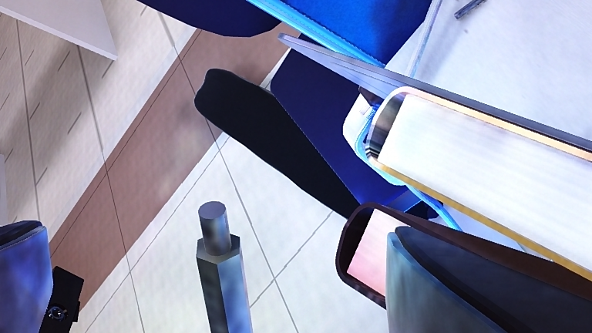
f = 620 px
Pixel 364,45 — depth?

Close to 49.5 centimeters.

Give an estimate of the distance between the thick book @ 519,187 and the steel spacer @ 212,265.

9.5 centimeters or so.

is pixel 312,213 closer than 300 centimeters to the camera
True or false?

true

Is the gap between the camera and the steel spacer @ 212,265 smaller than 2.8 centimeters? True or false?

false

